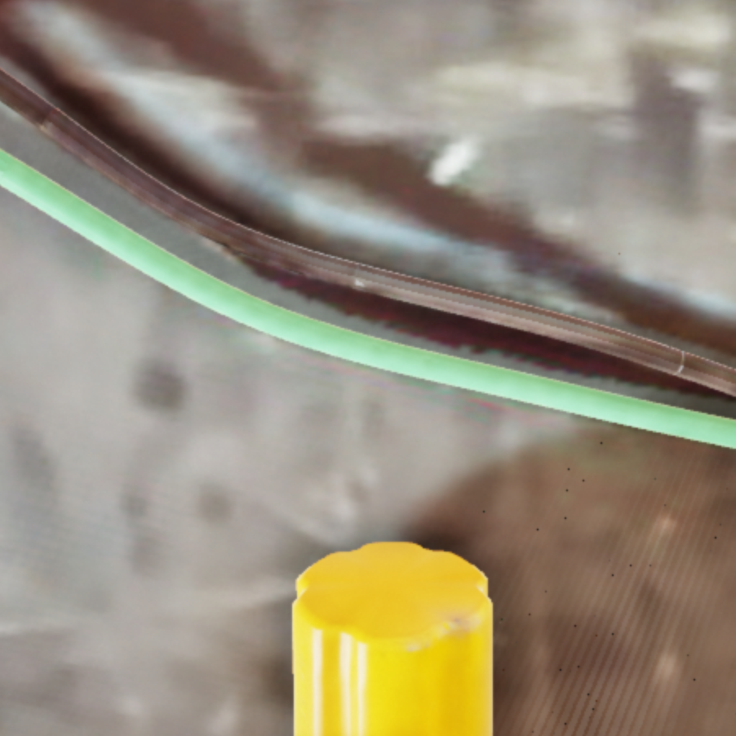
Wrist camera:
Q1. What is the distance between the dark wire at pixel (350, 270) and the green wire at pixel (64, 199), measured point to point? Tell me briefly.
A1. ~0.031 m

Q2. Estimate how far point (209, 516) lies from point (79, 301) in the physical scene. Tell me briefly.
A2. It comes to 0.030 m.

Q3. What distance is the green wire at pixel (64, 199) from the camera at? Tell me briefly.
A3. Depth: 0.105 m.

